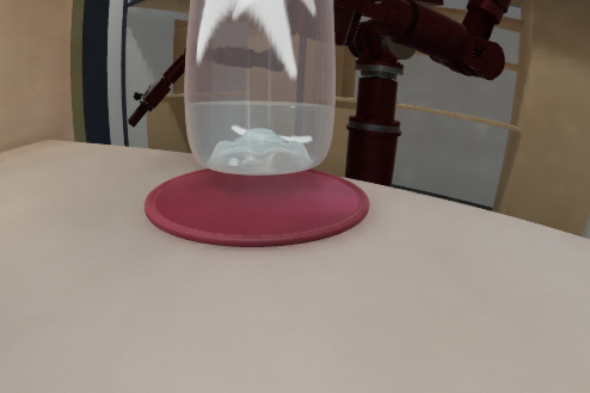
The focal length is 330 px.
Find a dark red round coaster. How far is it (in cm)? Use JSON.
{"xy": [244, 221], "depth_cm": 10.3}
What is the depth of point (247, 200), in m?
0.12
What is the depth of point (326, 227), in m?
0.10
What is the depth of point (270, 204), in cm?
11.8
